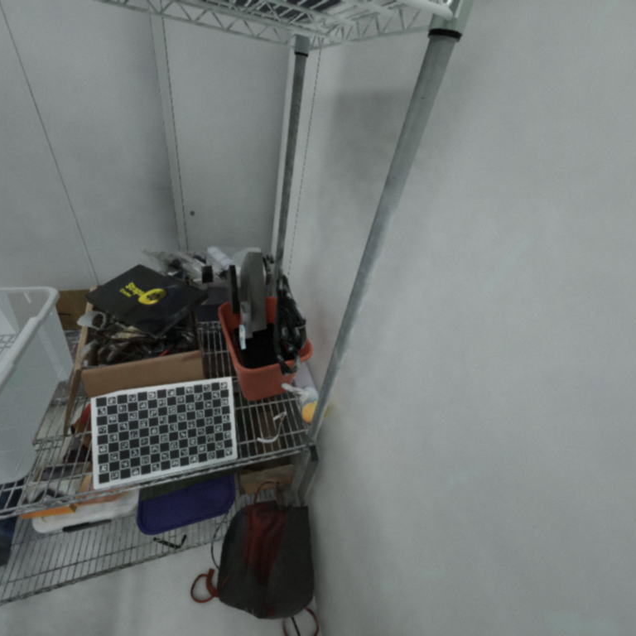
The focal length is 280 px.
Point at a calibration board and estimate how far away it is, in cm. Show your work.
Position in the image: (204, 418)
Edge pixels: (156, 386), (167, 473)
Span in pixels = √((167 − 156)² + (473 − 386)²) = 88 px
Real span ≈ 19.9 cm
Depth = focal length × real span / span in pixels = 280 × 19.9 / 88 = 63.3 cm
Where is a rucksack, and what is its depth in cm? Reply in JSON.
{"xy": [263, 546], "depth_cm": 89.2}
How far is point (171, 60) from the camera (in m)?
0.999
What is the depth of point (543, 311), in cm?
27.2
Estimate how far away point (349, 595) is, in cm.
74.4
